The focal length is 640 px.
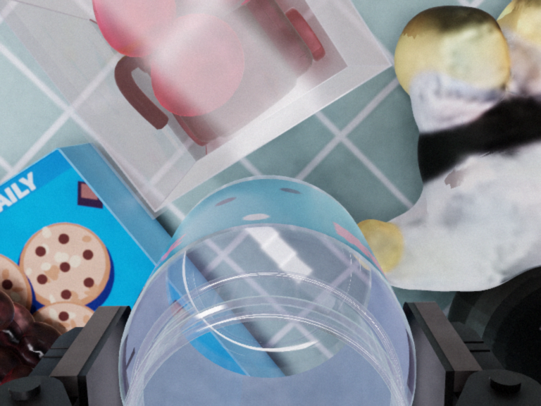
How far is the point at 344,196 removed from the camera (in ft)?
0.974

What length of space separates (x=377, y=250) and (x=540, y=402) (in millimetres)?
151

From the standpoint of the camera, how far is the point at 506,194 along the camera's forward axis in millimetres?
233

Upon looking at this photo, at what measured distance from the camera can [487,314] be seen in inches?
10.01

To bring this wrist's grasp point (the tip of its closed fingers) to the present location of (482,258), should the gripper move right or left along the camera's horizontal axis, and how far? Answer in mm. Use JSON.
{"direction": "right", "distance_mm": 81}

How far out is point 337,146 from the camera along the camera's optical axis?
0.292 m

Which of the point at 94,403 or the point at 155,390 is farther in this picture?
the point at 155,390

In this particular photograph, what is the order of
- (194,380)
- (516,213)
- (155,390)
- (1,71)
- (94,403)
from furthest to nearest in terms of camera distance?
1. (1,71)
2. (516,213)
3. (194,380)
4. (155,390)
5. (94,403)

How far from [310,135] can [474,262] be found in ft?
0.304

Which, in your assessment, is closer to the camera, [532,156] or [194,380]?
[194,380]

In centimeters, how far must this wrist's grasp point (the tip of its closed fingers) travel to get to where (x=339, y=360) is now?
5.4

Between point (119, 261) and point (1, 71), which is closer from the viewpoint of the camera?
point (119, 261)

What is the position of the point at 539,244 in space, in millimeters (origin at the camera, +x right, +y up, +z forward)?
(98, -15, 234)

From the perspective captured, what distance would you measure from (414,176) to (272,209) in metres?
0.160

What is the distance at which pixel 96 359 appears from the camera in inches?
4.75

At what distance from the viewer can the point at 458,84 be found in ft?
0.804

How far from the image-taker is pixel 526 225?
23.2 cm

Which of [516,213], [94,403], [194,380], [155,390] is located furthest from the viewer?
[516,213]

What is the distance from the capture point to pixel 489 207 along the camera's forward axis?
0.776 feet

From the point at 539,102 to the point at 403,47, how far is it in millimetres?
56

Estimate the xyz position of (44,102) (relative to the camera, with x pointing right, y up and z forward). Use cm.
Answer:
(-10.1, 4.5, 28.7)

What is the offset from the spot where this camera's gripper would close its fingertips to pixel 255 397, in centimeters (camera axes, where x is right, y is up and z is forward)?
(-0.4, -2.5, 4.1)

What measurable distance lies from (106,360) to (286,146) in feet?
0.587

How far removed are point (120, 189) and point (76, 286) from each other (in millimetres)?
48

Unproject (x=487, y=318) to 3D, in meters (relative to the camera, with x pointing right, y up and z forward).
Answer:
(0.086, -0.046, 0.254)

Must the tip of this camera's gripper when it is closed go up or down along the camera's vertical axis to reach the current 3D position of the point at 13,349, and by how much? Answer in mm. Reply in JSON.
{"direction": "down", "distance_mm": 22}

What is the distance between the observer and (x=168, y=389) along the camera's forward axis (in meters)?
0.169
